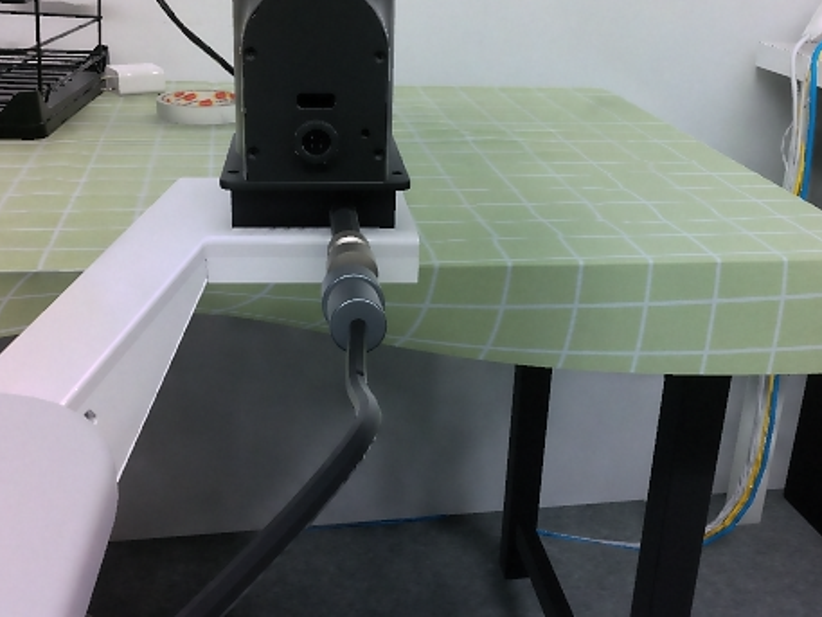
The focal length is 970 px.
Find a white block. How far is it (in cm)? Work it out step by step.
Location: (150, 80)
Endpoints: (106, 81), (165, 78)
Size in pixels = sqrt((165 - 106)**2 + (81 - 78)**2) = 59 px
Actual size ~ 6.3 cm
Depth = focal length * actual size / size in pixels = 970 * 6.3 / 59 = 103.6 cm
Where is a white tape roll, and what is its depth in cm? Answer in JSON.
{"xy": [182, 101], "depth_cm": 99.6}
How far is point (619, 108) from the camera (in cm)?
110.5
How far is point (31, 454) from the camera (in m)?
0.164
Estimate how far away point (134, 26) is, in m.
1.154
